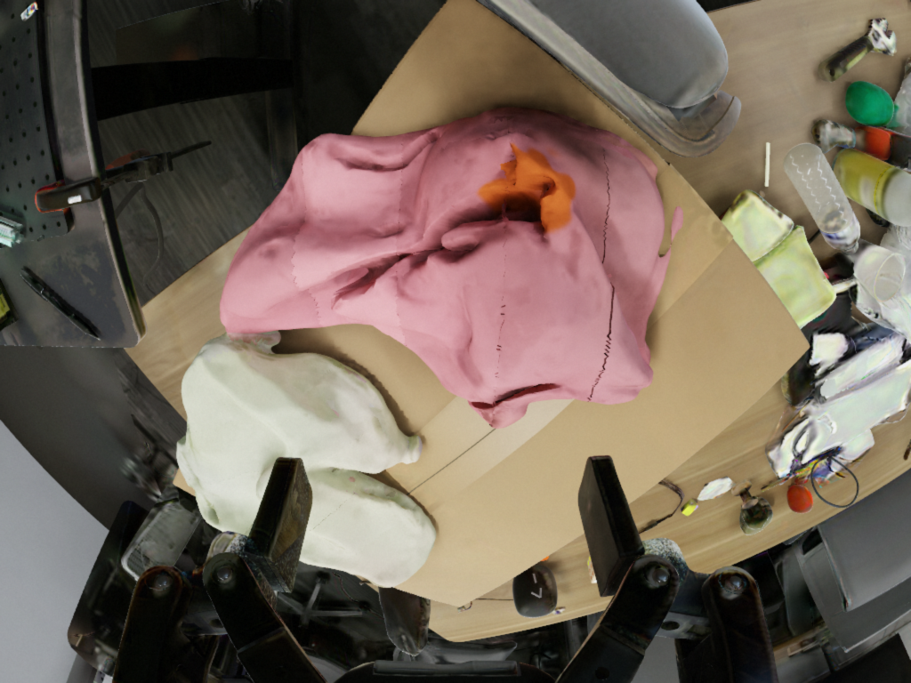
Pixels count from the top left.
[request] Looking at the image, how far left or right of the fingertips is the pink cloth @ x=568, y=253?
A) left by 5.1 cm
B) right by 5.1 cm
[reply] B
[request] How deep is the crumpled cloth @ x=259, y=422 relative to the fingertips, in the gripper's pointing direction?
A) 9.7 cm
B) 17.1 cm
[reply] A
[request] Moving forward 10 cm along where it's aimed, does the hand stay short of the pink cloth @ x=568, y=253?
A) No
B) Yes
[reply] A
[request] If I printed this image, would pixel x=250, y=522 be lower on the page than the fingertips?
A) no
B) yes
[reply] B
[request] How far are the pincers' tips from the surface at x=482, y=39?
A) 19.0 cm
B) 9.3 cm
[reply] A
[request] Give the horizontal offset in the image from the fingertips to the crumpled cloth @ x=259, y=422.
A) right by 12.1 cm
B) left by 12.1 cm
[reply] B
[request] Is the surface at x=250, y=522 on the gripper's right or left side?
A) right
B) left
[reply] B
